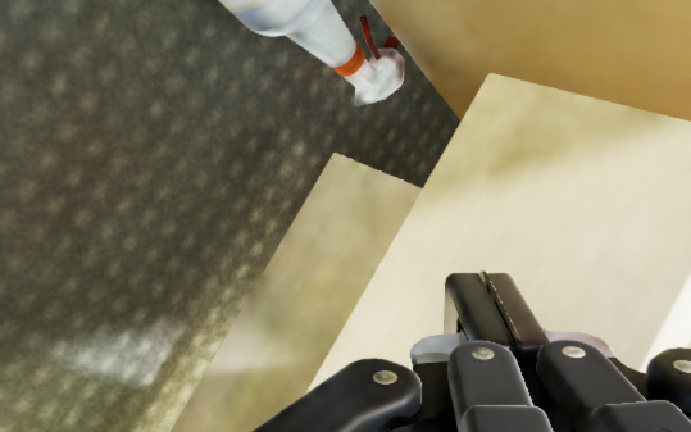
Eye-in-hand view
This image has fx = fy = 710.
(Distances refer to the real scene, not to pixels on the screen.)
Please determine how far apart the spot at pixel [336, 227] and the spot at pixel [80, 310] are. Close to 233 mm.
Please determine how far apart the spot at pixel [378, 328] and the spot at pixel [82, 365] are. Close to 484 mm.
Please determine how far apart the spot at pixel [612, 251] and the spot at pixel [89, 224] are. Close to 495 mm.
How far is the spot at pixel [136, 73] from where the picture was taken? The spot at pixel [136, 73] sits about 584 mm away.
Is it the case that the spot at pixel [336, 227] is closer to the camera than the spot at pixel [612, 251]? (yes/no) No
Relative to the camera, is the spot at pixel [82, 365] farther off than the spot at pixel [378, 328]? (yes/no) Yes
